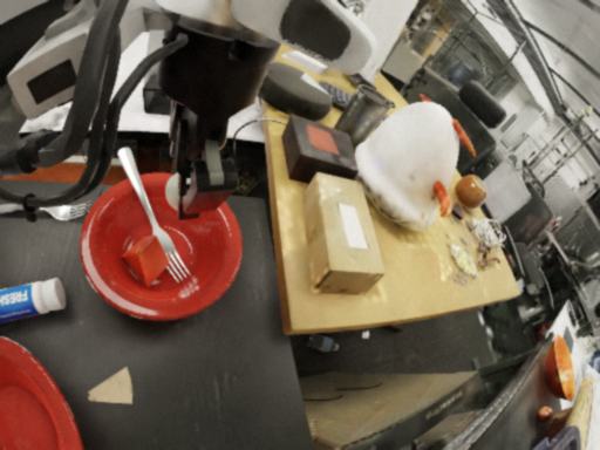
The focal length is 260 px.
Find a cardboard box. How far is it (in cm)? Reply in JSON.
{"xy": [348, 218], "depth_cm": 35.2}
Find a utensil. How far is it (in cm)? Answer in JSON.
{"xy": [133, 177], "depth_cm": 26.2}
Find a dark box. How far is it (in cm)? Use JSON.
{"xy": [300, 145], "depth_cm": 39.0}
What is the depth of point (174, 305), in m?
0.214
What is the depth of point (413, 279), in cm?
40.3
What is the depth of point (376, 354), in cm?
113.5
